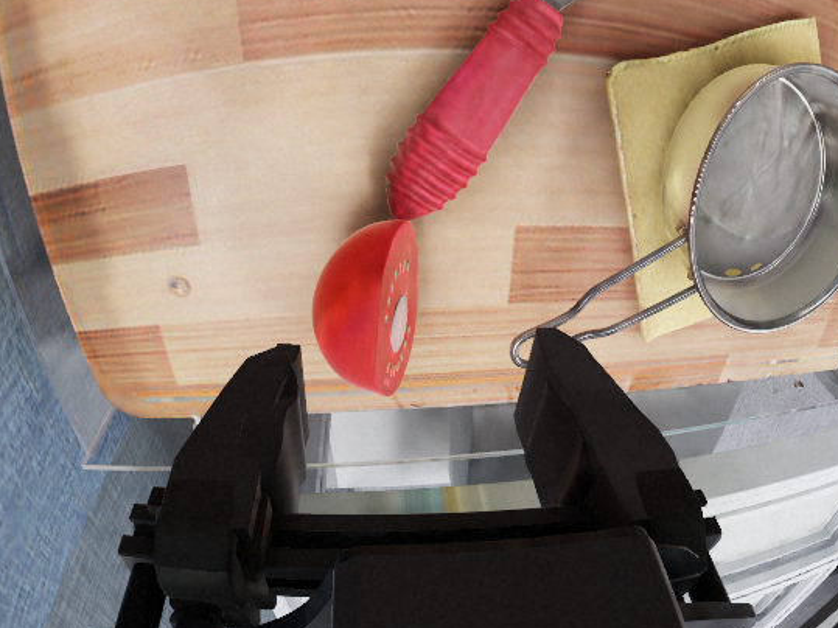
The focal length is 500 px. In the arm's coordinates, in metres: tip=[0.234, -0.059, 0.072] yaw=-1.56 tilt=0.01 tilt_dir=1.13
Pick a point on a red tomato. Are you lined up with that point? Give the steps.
Red tomato: at (381, 300)
Spot straight below the gripper: (402, 284)
Offset right in the image: about -0.007 m
Offset up in the image: about 0.005 m (as if seen from straight overhead; perspective puts the point's pixel below the landing spot)
Image right, in the arm's axes = (cos(yaw), sin(yaw)) = (cos(-1.56), sin(-1.56)) = (0.011, -1.000)
Image up, in the arm's axes = (-sin(yaw), cos(yaw)) = (1.000, 0.011)
Move = offset right * image right + offset up * image up = -0.007 * (0.011, -1.000) + 0.005 * (1.000, 0.011) = (0.005, 0.007) m
Target = tip + move = (0.234, -0.059) + (0.005, 0.007) = (0.239, -0.052) m
Length of the move = sqrt(0.005^2 + 0.007^2) = 0.009 m
Lined up (within 0.02 m)? 0.009 < 0.02, so yes
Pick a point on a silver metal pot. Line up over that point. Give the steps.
Silver metal pot: at (793, 150)
Spot straight below the gripper: (402, 284)
Offset right in the image: about 0.153 m
Offset up in the image: about 0.058 m
Image right, in the arm's axes = (cos(yaw), sin(yaw)) = (cos(-1.56), sin(-1.56)) = (0.011, -1.000)
Image up, in the arm's axes = (-sin(yaw), cos(yaw)) = (1.000, 0.011)
Move = offset right * image right + offset up * image up = 0.153 * (0.011, -1.000) + 0.058 * (1.000, 0.011) = (0.060, -0.152) m
Target = tip + move = (0.234, -0.059) + (0.060, -0.152) = (0.294, -0.211) m
Length of the move = sqrt(0.060^2 + (-0.152)^2) = 0.163 m
Lined up already (within 0.02 m)? 0.163 >= 0.02, so no
